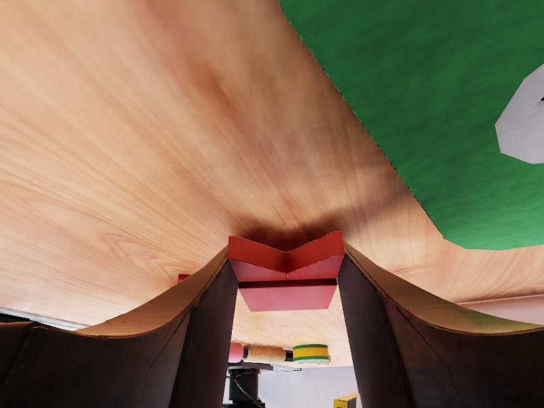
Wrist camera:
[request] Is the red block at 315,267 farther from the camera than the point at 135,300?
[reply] no
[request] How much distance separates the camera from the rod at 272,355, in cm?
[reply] Estimated at 45.8 cm.
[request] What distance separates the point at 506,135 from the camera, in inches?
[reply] It's roughly 2.7 in from the lens.
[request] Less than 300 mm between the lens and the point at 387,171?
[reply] yes
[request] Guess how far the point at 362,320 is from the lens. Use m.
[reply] About 0.103 m.
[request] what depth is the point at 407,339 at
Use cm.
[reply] Looks like 7.0 cm.
